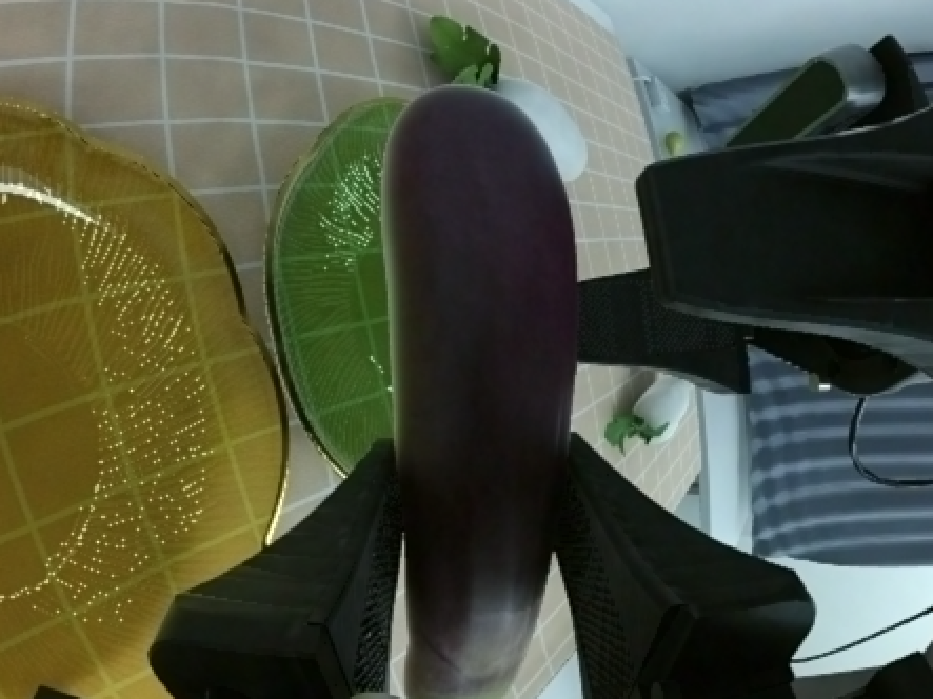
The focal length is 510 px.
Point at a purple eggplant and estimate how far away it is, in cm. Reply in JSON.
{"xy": [455, 245], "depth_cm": 8.7}
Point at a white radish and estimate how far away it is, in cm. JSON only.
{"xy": [647, 413], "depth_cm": 50.8}
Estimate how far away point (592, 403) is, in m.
0.474
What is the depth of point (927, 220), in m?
0.061
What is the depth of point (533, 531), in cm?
9.7
